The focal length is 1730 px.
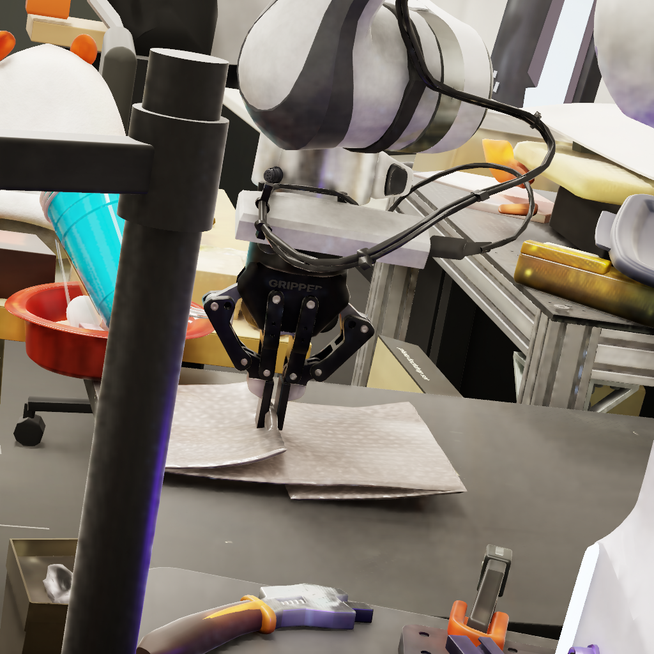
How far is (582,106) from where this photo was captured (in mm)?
2114

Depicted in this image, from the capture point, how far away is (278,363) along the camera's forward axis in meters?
1.572

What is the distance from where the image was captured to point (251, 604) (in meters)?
0.961

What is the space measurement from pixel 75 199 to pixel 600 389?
3.399 feet

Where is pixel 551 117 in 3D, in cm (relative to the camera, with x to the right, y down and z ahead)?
(26.6, -24.9, 205.9)

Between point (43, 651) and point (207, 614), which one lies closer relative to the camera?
point (207, 614)

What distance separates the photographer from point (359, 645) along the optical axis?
3.209ft

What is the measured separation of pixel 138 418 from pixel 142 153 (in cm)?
11.0

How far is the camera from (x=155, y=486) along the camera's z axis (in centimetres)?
72.0

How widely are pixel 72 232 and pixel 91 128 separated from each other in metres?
0.296

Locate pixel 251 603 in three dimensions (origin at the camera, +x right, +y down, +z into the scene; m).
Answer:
(-0.042, 0.153, 0.961)

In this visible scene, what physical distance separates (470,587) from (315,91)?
33.5cm

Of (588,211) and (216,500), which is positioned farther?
(588,211)

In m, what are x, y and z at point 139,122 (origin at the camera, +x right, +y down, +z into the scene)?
(-0.073, -0.080, 0.680)

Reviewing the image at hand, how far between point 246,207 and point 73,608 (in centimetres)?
49.1

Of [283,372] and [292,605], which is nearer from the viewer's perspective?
[292,605]

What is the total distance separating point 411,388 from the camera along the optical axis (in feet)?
6.241

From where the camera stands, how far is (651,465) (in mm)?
807

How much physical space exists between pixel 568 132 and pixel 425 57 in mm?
909

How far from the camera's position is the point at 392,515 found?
4.066 feet

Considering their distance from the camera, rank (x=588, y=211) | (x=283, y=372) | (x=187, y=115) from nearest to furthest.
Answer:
(x=187, y=115), (x=283, y=372), (x=588, y=211)

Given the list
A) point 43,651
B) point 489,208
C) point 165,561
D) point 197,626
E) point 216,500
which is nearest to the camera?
point 197,626

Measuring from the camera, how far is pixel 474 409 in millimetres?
1550
